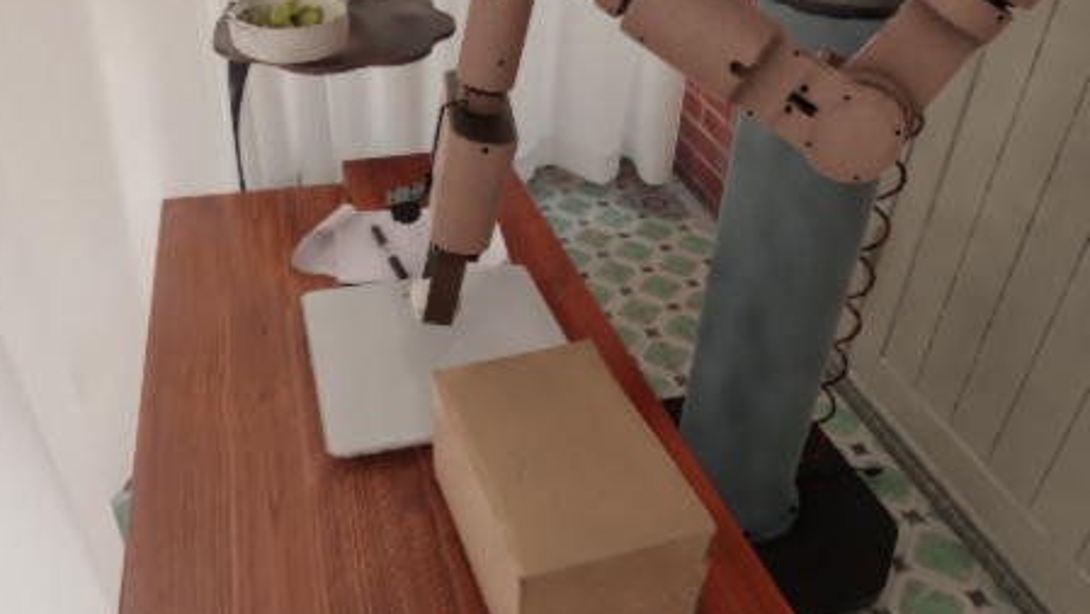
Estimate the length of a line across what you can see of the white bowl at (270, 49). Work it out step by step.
Physical size ≈ 15.9 cm
Edge pixels: (230, 26), (346, 26)
Apparent size = 346 - 230 = 116 px
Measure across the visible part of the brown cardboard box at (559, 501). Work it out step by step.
Physical size ≈ 17.9 cm
Edge pixels: (461, 540), (670, 458)
Apparent size = √((670 - 461)² + (540 - 458)²) = 225 px
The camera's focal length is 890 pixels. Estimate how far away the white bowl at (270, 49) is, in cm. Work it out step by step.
Depth = focal length · physical size / apparent size = 890 · 15.9 / 116 = 122.0 cm
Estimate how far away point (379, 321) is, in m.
0.95
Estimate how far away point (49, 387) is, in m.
0.79
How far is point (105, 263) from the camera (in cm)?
108.4
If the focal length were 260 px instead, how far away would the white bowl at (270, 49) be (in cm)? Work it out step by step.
Depth = focal length · physical size / apparent size = 260 · 15.9 / 116 = 35.6 cm
